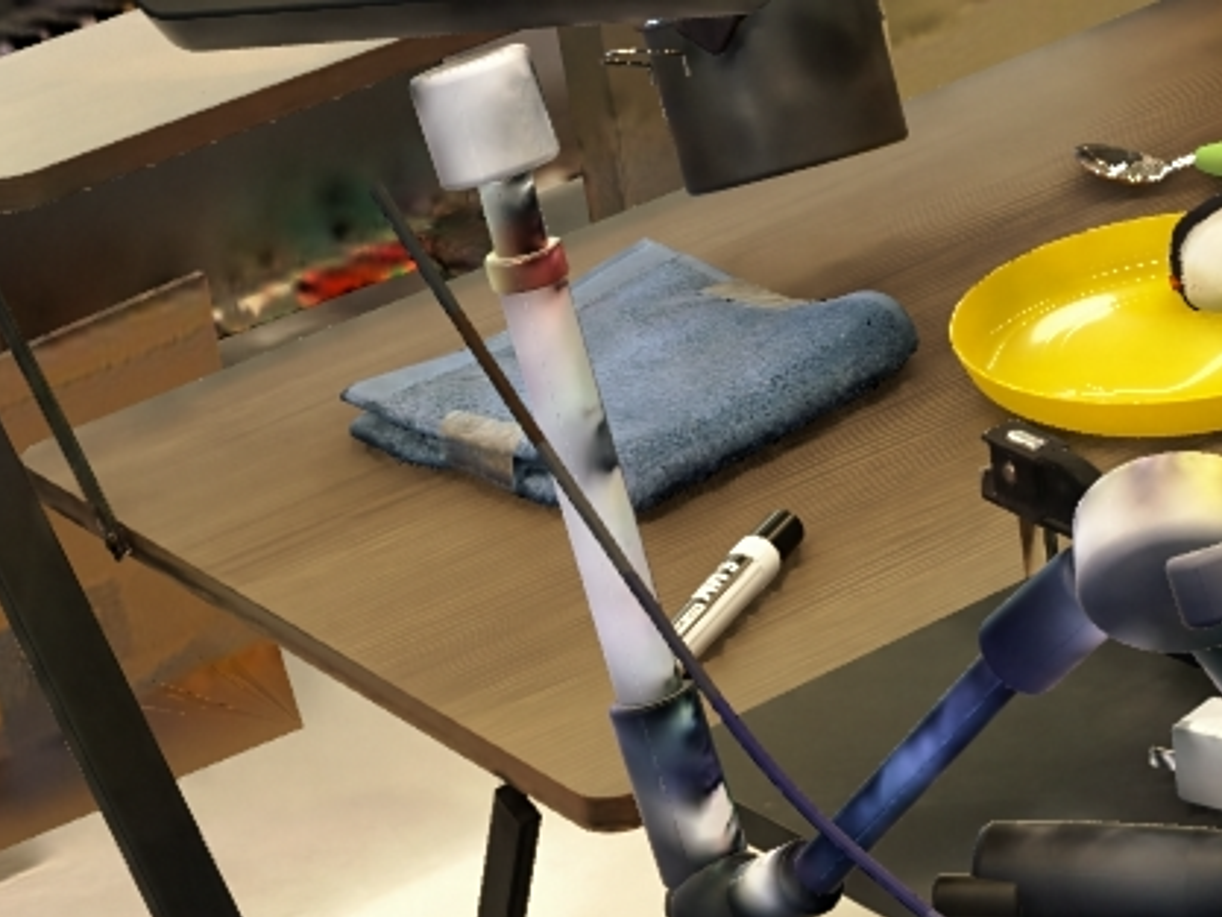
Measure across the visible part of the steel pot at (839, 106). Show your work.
Real size ≈ 8.8 cm
Opposite edges: (664, 111), (890, 63)
Size in the image = √((890 - 664)² + (111 - 63)²) = 231 px
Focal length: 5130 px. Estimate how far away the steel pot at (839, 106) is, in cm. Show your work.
Distance = focal length × real size / size in the image = 5130 × 8.8 / 231 = 195.4 cm
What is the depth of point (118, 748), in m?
2.057
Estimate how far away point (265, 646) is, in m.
3.400
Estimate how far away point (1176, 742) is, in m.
1.622
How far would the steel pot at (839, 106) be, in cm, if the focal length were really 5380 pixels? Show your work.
Distance = focal length × real size / size in the image = 5380 × 8.8 / 231 = 205.0 cm
